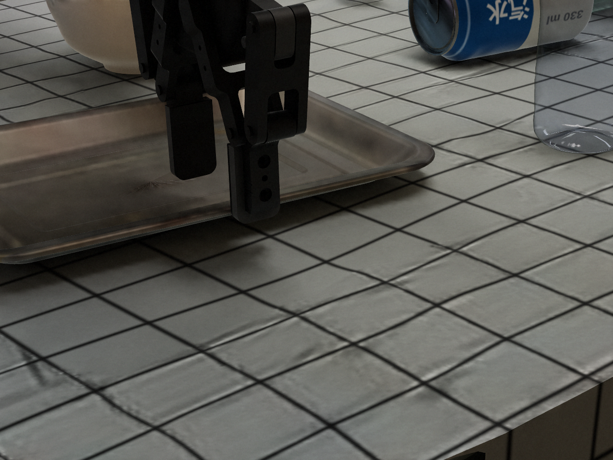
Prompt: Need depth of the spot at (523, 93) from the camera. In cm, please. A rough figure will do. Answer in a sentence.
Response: The spot at (523, 93) sits about 88 cm away.

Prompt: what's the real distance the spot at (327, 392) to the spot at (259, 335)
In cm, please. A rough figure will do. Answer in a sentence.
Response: I get 5 cm.

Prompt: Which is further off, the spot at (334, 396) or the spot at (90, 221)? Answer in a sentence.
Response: The spot at (90, 221) sits farther back.

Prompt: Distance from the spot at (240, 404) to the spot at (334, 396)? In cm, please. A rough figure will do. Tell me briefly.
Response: Somewhere around 3 cm.

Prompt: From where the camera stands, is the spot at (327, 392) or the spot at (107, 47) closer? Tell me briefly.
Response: Should be the spot at (327, 392).

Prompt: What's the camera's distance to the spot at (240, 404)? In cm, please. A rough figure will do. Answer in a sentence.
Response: I'd say 53 cm.

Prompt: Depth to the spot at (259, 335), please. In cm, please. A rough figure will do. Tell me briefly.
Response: Estimated at 58 cm.

